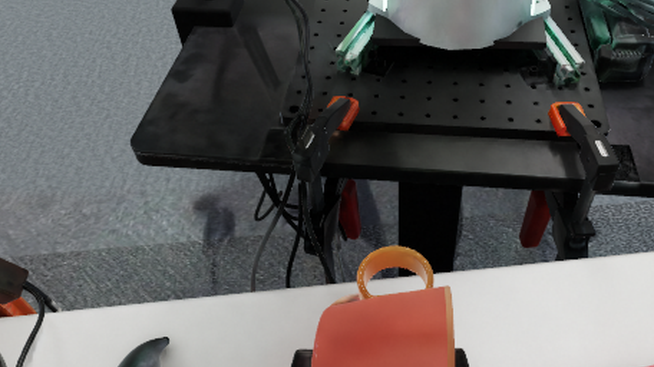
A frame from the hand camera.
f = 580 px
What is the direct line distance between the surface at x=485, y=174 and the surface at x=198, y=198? Straight line: 114.8 cm.
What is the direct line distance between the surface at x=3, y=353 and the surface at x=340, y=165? Straight line: 29.5 cm.
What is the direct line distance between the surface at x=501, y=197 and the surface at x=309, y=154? Straight line: 108.3 cm.
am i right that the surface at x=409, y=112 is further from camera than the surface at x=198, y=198 No.
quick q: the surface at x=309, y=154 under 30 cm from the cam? No.
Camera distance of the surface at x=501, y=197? Approximately 144.4 cm.
